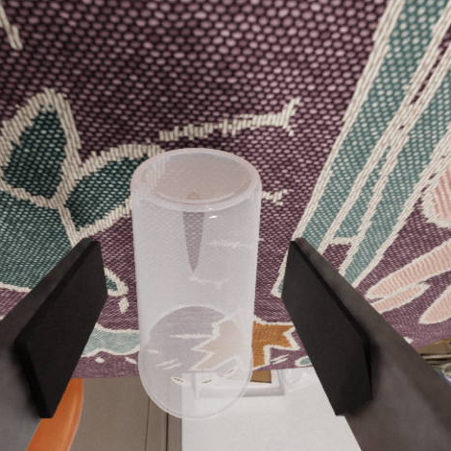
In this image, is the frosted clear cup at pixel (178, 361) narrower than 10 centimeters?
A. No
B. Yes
B. Yes
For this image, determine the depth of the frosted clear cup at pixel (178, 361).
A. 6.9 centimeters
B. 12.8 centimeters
B. 12.8 centimeters
